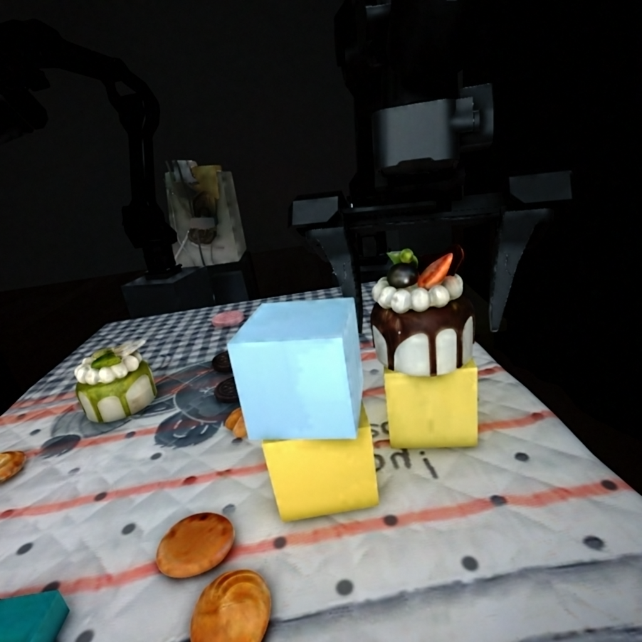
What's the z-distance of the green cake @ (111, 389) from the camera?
0.370 m
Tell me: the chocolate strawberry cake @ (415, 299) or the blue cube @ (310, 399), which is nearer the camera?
the blue cube
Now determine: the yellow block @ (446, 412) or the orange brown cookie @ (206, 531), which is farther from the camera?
the yellow block
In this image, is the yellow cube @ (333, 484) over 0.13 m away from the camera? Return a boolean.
true
